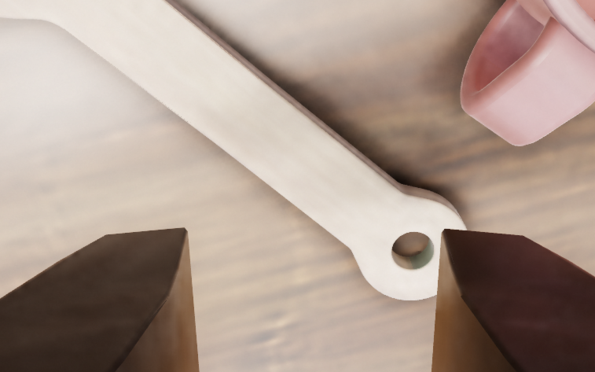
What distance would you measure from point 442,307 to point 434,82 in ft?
0.246

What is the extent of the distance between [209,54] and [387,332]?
79 millimetres

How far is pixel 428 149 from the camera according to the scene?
0.132 meters

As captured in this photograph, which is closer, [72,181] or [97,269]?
[97,269]

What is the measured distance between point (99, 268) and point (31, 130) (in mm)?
87

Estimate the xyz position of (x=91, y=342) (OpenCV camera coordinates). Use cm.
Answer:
(-1.4, 1.1, 4.3)

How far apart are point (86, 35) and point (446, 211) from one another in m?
0.081

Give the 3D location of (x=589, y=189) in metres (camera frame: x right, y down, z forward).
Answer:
(0.068, 0.001, 0.135)

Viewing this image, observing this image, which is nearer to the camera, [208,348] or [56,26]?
[56,26]

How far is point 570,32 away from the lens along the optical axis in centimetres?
8.3

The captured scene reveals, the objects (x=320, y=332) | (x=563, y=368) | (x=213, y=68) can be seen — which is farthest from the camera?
(x=320, y=332)

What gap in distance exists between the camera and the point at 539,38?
0.279 feet

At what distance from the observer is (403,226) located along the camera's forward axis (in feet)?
0.424

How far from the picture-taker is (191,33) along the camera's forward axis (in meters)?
0.116

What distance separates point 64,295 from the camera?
0.169 feet

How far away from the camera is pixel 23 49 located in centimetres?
12.6

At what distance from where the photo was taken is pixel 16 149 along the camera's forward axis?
0.435 ft

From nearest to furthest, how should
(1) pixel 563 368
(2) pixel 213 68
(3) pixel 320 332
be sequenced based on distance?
(1) pixel 563 368, (2) pixel 213 68, (3) pixel 320 332

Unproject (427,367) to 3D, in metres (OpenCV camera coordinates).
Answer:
(0.033, 0.046, 0.150)

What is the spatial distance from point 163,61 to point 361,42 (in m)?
0.041

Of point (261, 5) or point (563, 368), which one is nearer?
point (563, 368)

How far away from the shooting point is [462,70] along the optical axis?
0.416 ft

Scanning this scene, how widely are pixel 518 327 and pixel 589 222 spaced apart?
10.8cm
